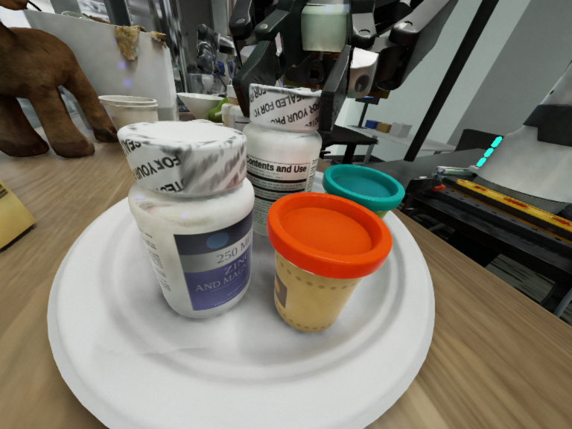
* **farthest of the white bottle seen at (211, 249) and the dried leaves seen at (123, 33):** the dried leaves
* **point (7, 231) observed depth:** 0.114m
* **farthest of point (555, 408) and point (307, 425):** point (555, 408)
* **depth diff the brown toy animal seen at (42, 65) - point (229, 240):** 0.116m
* **estimated 3D distance, the white bottle seen at (211, 249) to the dried leaves seen at (123, 33):** 0.389m
* **distance from the brown toy animal seen at (42, 65) to point (202, 258):** 0.299m
